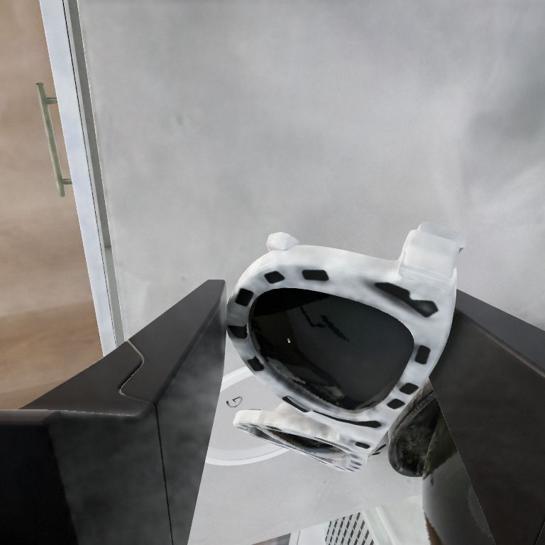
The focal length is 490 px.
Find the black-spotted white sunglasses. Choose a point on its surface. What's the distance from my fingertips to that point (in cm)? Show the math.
Where the fingertips would meet: at (311, 301), depth ≈ 11.1 cm
Black-spotted white sunglasses: at (367, 322), depth ≈ 9.2 cm
Forward = object depth - fingertip depth = 9.2 - 11.1 = -1.9 cm
Right of the fingertips ≈ 0.8 cm
Down from the fingertips ≈ 0.3 cm
Straight-line distance = √(forward² + right² + down²) = √((-1.9)² + 0.8² + 0.3²) = 2.1 cm
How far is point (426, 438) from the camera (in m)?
0.457
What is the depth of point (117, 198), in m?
0.215
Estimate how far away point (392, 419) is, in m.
0.110
